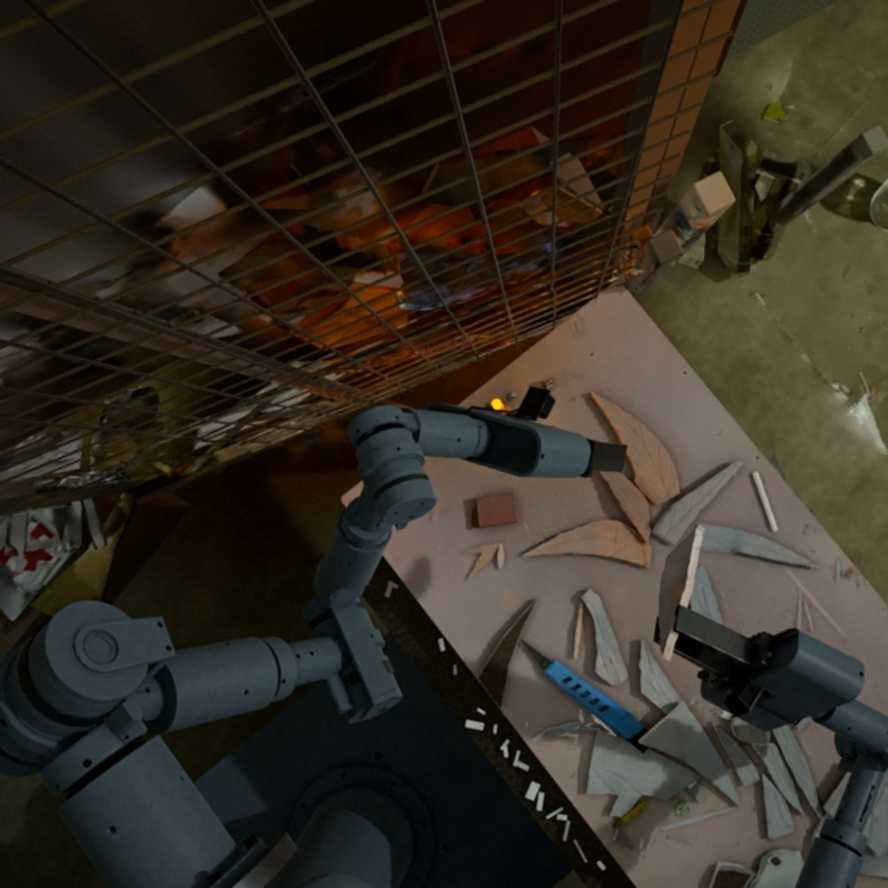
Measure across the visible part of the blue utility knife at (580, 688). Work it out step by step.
Physical span ~ 19.3 cm
Endpoints: (522, 641), (641, 737)
Span in the image = sqrt((641 - 522)**2 + (737 - 641)**2) = 153 px
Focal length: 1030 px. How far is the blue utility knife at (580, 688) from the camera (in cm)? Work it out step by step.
Depth = focal length * physical span / span in the image = 1030 * 19.3 / 153 = 129.9 cm
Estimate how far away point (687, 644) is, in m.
1.08
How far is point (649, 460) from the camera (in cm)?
133.4
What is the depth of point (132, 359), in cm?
204.2
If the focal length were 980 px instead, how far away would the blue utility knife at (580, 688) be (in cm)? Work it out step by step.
Depth = focal length * physical span / span in the image = 980 * 19.3 / 153 = 123.6 cm
